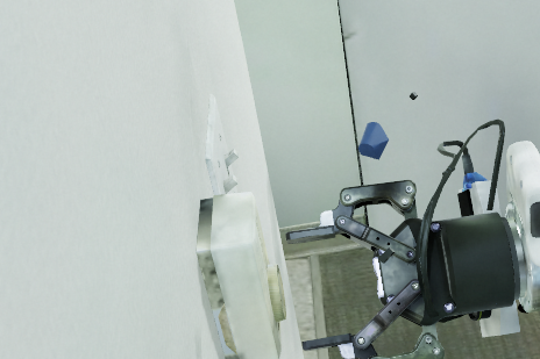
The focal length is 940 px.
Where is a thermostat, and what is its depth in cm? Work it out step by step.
Location: (246, 344)
Opposite edges: (206, 287), (267, 273)
Size in the image = √((267 − 206)² + (287 − 273)²) = 63 px
Actual size ≈ 4.6 cm
Distance from the camera = focal length × actual size ÷ size in the image = 940 × 4.6 ÷ 63 = 68.6 cm
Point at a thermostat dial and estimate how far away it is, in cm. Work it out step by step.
Location: (272, 280)
Opposite edges: (272, 265), (280, 320)
Size in the image = √((280 − 272)² + (320 − 265)²) = 56 px
Actual size ≈ 4.2 cm
Distance from the camera = focal length × actual size ÷ size in the image = 940 × 4.2 ÷ 56 = 70.5 cm
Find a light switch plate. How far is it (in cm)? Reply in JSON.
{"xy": [215, 177], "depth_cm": 77.7}
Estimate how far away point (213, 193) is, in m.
0.781
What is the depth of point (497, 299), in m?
0.705
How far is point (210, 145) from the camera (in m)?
0.781
